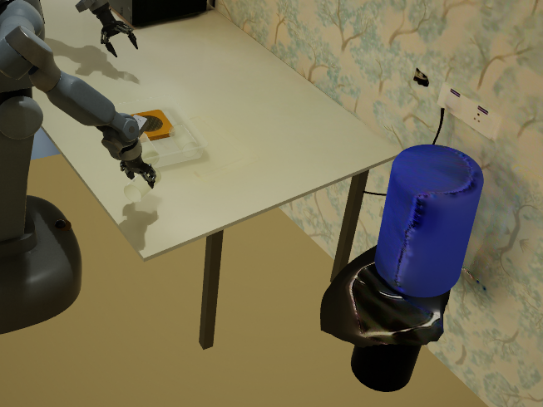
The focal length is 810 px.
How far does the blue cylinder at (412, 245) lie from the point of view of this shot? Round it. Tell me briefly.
2.4 m from the camera.
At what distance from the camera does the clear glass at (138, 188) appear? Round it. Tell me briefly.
Around 2.4 m.
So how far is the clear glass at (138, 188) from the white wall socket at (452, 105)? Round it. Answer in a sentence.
My estimate is 1.0 m.
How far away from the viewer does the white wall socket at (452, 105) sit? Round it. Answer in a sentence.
I'd estimate 2.6 m.
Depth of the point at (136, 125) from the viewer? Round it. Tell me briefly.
Roughly 2.2 m.
